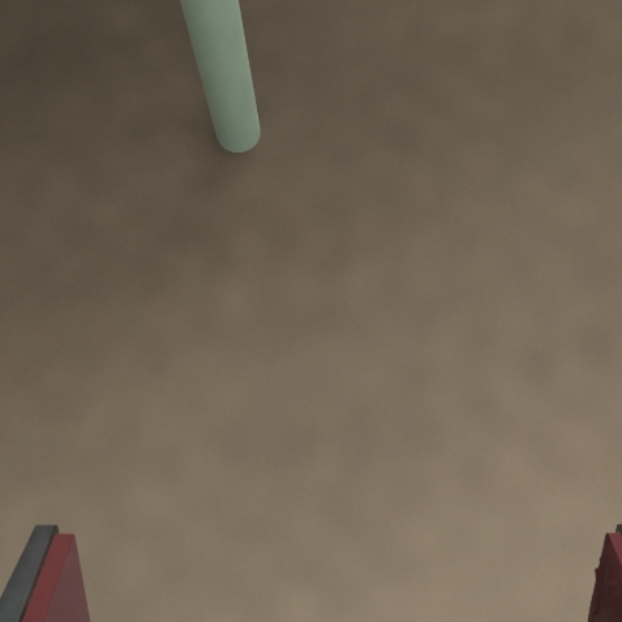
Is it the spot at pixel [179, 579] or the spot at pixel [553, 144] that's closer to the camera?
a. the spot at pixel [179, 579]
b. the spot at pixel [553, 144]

a

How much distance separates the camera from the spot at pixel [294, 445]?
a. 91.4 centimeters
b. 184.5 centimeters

a

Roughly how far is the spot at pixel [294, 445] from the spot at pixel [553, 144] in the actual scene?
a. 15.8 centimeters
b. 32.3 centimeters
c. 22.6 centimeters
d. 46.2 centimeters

d

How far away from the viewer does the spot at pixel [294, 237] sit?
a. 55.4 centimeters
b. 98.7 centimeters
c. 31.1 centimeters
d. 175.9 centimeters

b

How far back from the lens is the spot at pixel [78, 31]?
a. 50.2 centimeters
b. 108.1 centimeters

b

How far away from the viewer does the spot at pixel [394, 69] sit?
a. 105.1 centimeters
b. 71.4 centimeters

a

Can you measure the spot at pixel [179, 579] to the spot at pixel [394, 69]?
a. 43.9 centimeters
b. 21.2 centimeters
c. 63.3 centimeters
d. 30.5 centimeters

c

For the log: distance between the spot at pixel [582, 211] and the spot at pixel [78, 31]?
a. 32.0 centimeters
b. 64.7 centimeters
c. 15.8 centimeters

b

